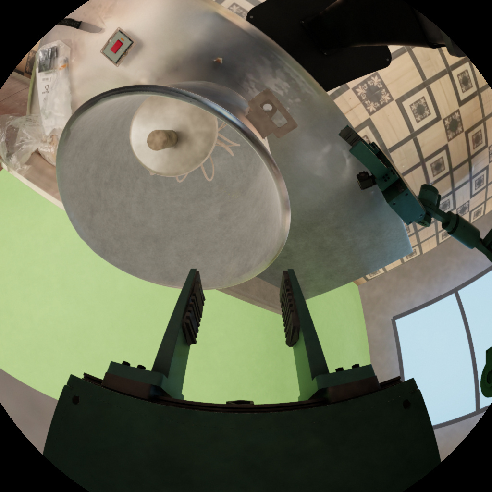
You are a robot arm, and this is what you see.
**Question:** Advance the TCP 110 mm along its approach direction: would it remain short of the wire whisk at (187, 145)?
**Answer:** Yes

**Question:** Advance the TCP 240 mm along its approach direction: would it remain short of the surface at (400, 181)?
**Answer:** No

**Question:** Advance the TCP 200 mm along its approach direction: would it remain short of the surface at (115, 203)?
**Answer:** Yes

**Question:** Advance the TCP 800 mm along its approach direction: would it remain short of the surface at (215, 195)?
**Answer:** No

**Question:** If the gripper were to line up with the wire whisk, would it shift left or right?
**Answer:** Left

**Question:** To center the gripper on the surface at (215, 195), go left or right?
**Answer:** Left

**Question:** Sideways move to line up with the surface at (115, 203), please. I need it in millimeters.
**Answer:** Left 272 mm

